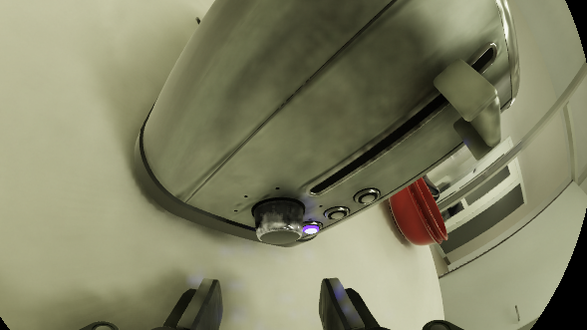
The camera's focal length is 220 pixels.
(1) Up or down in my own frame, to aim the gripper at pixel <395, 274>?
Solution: down
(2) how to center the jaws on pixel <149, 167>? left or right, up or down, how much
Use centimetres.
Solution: left 6.0, up 5.7
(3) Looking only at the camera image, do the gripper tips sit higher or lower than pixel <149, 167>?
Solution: Lower
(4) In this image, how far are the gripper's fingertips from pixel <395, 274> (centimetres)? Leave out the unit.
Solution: 25.4
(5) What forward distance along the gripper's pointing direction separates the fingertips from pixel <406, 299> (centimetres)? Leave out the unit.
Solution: 13.8
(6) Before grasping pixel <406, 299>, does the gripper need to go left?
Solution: Nope
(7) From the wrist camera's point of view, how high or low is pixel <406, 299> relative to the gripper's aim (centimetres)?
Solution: down 14.5
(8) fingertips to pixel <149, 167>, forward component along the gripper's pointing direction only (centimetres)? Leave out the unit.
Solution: 1.0
